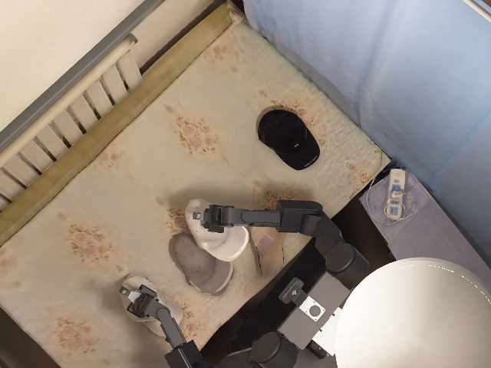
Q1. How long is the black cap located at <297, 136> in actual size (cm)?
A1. 28

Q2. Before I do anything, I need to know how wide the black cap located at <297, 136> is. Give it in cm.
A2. 17

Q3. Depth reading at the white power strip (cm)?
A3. 470

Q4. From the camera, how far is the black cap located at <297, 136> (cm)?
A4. 466

